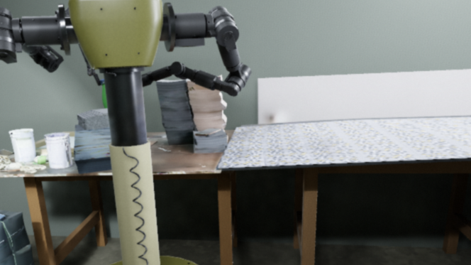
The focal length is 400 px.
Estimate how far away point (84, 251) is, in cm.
285.8
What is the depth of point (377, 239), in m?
2.719
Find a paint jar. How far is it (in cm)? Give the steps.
Location: (60, 154)
Edge pixels: (56, 132), (60, 168)
Apparent size = sqrt((60 - 56)^2 + (168 - 132)^2) = 36 px
Real size: about 17.5 cm
Distance from the camera = focal length * real size / apparent size = 400 * 17.5 / 36 = 194.4 cm
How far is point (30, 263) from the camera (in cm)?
188.7
